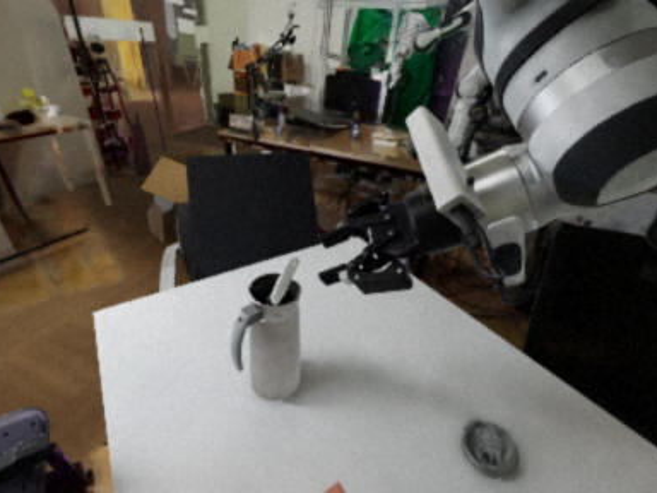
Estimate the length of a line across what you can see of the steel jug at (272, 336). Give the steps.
True size ≈ 11.2 cm
Endpoints: (230, 336), (298, 336)
Size in the image = 298 - 230 = 68 px
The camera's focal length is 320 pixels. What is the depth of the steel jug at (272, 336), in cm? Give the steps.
Depth = focal length × true size / size in the image = 320 × 11.2 / 68 = 52.7 cm
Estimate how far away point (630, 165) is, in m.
0.198
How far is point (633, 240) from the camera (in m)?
0.674
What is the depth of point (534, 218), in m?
0.294
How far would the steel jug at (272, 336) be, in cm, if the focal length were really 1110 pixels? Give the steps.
Depth = focal length × true size / size in the image = 1110 × 11.2 / 68 = 182.8 cm
